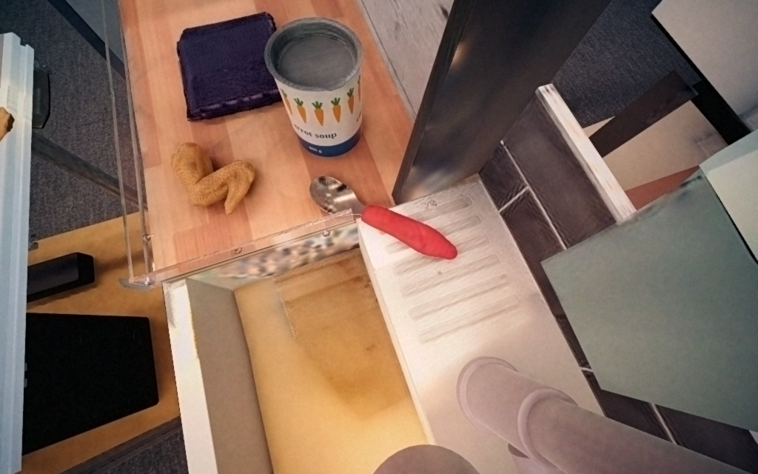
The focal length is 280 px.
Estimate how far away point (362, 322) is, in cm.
31.0
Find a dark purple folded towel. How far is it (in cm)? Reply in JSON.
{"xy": [227, 87], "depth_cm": 25.5}
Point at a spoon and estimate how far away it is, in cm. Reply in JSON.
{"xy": [423, 238], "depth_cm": 22.0}
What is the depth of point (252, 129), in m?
0.261
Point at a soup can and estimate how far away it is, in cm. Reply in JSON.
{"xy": [317, 124], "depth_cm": 21.3}
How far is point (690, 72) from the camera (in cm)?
101.5
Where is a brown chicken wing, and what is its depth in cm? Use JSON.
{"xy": [240, 177], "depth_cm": 22.7}
